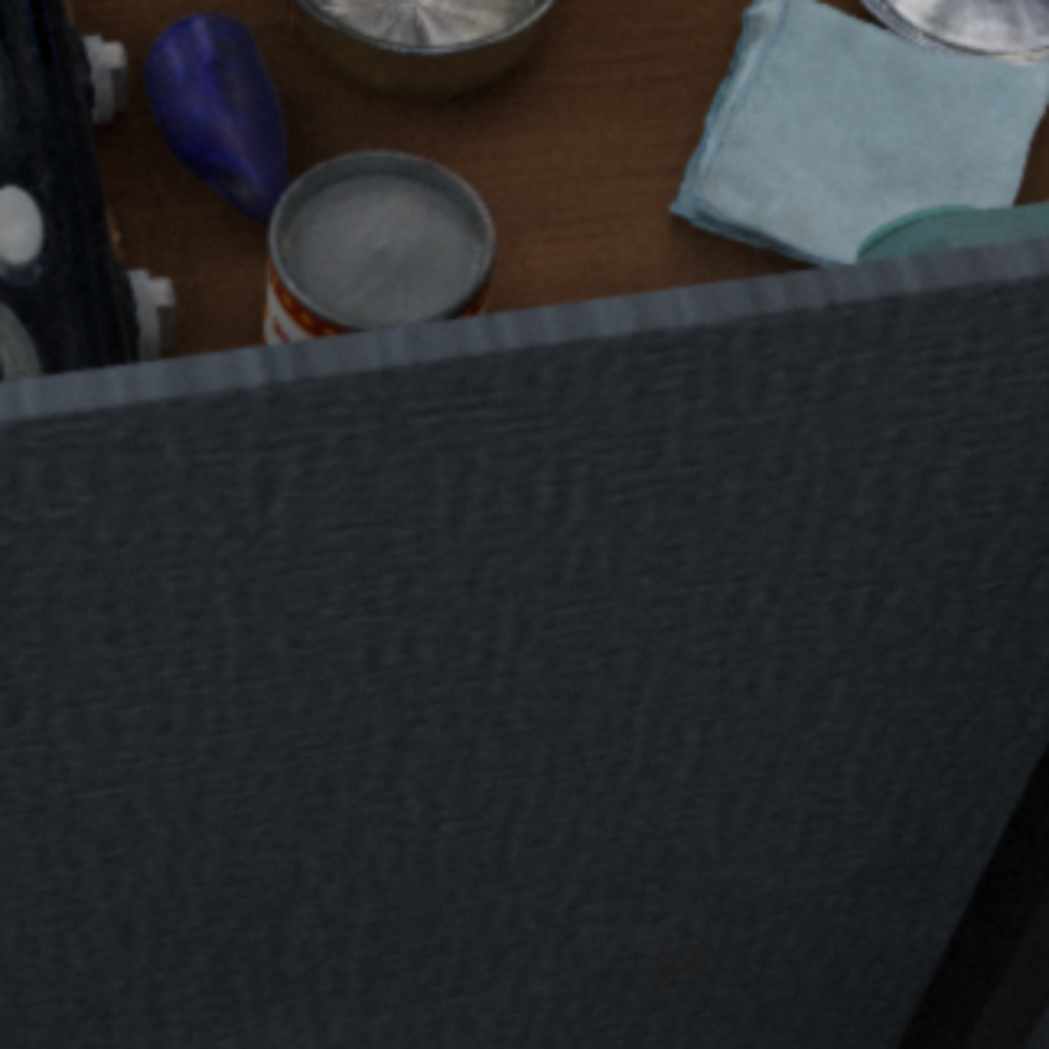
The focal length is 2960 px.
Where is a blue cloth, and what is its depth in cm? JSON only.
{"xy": [838, 99], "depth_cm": 96.3}
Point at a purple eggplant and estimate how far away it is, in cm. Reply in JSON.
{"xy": [206, 122], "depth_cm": 91.3}
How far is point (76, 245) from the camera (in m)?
0.87
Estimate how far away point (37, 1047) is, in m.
0.71
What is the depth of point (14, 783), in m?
0.60
